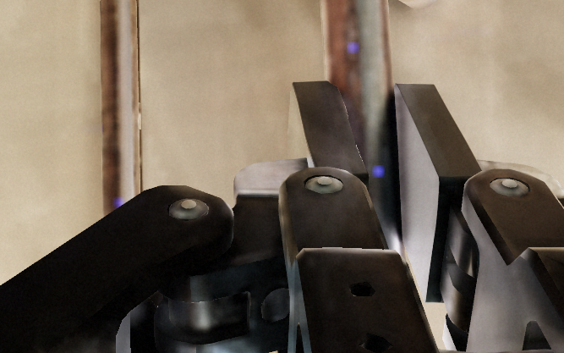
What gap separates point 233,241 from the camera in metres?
0.124

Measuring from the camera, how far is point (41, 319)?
99 millimetres

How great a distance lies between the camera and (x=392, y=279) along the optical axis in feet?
0.330

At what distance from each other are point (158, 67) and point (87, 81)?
0.425ft

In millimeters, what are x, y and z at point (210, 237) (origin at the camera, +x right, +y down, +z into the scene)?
(-9, 7, 116)

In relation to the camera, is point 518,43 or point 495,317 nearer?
point 495,317

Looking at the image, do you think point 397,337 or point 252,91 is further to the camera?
point 252,91

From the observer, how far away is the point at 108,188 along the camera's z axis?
295 mm

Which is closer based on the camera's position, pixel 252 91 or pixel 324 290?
pixel 324 290

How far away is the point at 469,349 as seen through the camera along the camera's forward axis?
0.419 ft

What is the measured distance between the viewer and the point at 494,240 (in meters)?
0.118

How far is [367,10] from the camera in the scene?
16.4 cm

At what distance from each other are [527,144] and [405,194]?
0.037 m

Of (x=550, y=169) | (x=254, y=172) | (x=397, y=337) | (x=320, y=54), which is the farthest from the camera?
(x=320, y=54)

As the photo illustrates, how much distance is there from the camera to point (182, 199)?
122 mm

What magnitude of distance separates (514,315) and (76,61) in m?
0.277

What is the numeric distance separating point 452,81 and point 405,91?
33mm

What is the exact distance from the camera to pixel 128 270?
108 mm

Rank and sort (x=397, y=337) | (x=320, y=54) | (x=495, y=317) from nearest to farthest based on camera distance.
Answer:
(x=397, y=337), (x=495, y=317), (x=320, y=54)

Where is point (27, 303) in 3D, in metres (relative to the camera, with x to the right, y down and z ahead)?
(-0.027, 0.013, 0.101)

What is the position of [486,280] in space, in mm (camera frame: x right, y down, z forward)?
(25, 13, 120)

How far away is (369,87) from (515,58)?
0.132 ft

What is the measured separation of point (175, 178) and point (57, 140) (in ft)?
0.483
